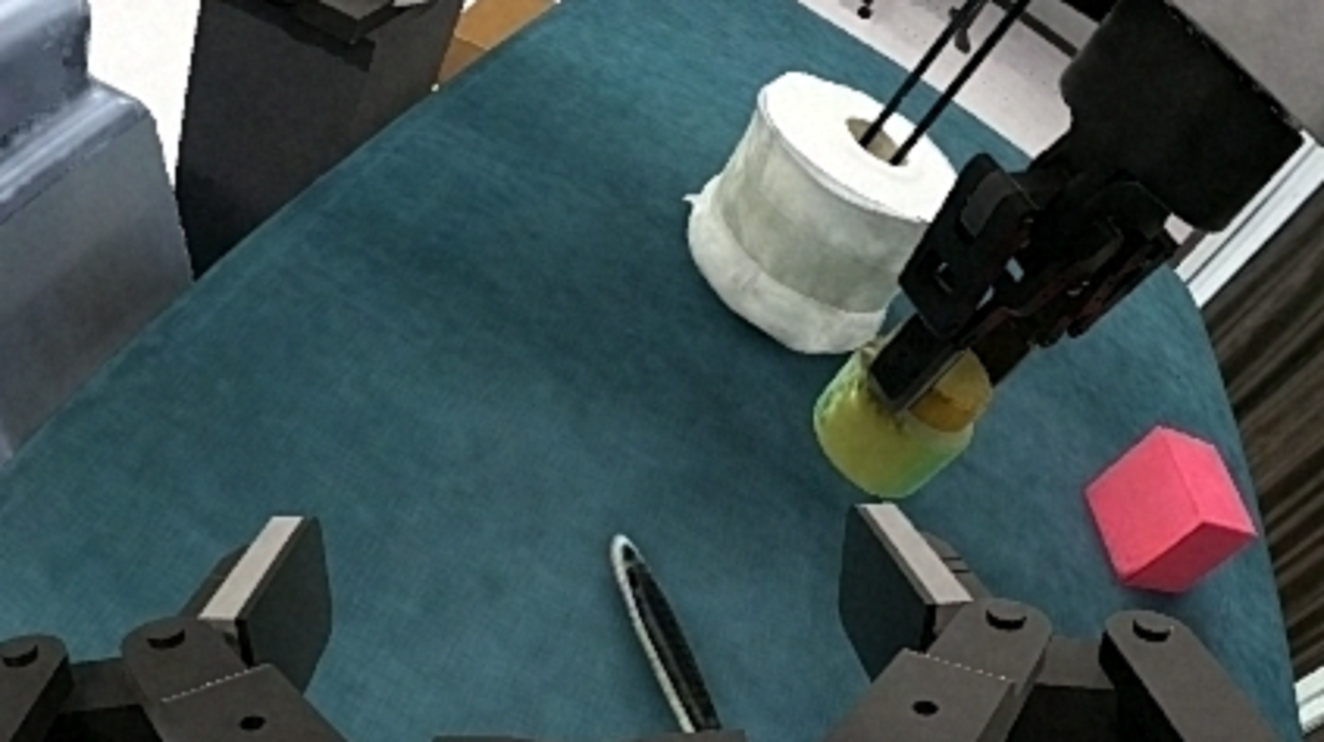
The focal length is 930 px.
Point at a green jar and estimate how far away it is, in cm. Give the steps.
Pixel: (856, 443)
Endpoints: (835, 378), (935, 474)
Size in pixels = √((935 - 835)² + (474 - 378)²) = 139 px
Actual size ≈ 5.5 cm
Distance from the camera = focal length · actual size / size in pixels = 930 · 5.5 / 139 = 36.8 cm
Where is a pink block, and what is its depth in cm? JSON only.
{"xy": [1150, 505], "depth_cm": 48.5}
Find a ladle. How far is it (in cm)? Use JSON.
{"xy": [696, 718], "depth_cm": 31.0}
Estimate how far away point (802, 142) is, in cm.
44.2
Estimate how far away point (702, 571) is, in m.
0.377
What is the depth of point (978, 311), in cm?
28.5
